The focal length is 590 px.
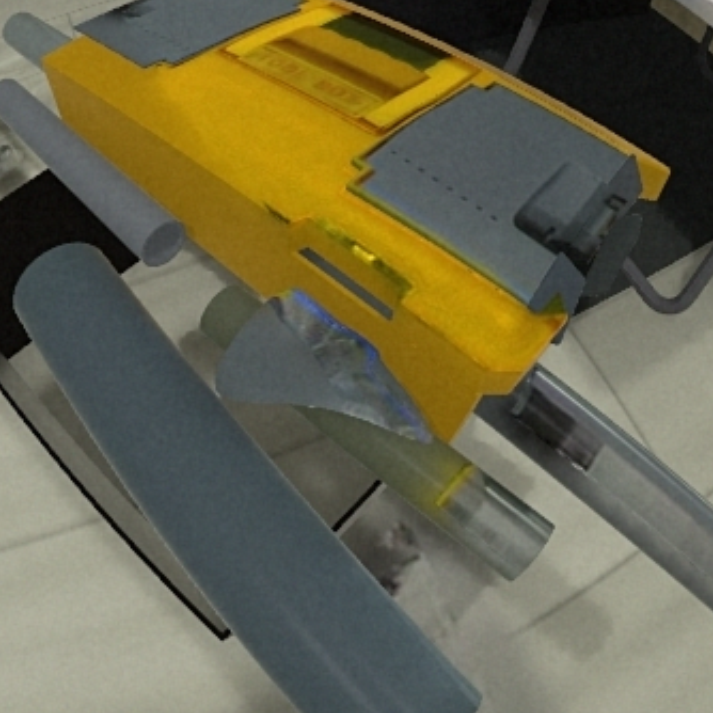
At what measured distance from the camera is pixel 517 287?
253mm

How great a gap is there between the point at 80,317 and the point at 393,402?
0.15m

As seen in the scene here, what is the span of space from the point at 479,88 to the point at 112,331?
0.825 feet

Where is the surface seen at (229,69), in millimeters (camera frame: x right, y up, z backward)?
(-73, 175, -324)

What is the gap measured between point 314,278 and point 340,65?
0.15 metres

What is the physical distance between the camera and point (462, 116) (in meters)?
0.31

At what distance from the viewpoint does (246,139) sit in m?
0.29

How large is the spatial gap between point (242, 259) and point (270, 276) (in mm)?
23

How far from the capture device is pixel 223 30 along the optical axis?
34.5cm

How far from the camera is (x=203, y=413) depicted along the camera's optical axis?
0.24 metres

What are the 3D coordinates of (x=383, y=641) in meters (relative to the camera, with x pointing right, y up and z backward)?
(0.013, -0.104, -0.200)

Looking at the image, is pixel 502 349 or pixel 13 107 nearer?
pixel 502 349

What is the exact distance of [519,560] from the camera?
0.806 feet

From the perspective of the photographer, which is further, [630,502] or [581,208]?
[581,208]

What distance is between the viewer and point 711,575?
0.24m

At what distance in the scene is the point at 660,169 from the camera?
329 millimetres

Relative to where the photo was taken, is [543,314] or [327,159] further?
[327,159]
